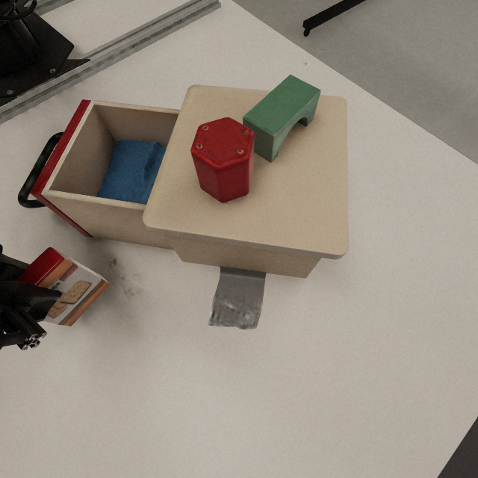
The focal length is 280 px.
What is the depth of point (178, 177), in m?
0.218
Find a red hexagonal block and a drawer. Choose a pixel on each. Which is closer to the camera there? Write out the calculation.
Red hexagonal block: at (215, 170), depth ≈ 17.1 cm
Drawer: at (72, 172), depth ≈ 26.1 cm
Depths: 17.1 < 26.1
Closer: red hexagonal block
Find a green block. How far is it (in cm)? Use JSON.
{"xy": [282, 115], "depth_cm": 20.0}
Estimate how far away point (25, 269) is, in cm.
19.8
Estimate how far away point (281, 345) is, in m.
0.264
